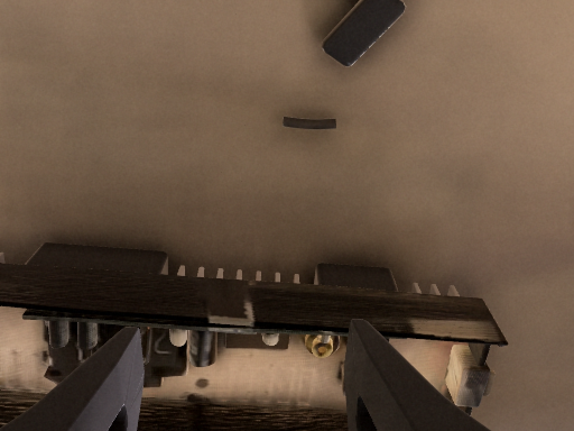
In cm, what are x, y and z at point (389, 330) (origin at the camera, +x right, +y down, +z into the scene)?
(2.7, 3.1, 15.2)

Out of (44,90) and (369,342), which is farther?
(44,90)

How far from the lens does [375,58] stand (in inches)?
6.54

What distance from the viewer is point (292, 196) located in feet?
0.602

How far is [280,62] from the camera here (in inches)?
6.55

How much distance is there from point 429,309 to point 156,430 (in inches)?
3.50

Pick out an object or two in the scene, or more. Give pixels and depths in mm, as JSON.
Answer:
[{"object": "insulation scrap", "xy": [326, 125], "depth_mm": 170}, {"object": "black rectangular block", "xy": [362, 30], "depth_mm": 156}]

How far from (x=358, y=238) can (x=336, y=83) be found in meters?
0.052

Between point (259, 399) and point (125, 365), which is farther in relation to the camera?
point (259, 399)

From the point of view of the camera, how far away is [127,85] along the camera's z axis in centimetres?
16.9

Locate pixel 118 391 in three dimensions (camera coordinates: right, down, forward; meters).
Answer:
(-0.028, 0.029, 0.094)

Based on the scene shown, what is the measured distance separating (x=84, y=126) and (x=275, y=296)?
0.078 meters

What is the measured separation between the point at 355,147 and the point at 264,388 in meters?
0.082

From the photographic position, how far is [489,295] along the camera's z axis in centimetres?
19.9

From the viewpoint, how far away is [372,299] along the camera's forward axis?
165mm

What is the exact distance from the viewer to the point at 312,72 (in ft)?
0.550

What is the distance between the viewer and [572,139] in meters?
0.176
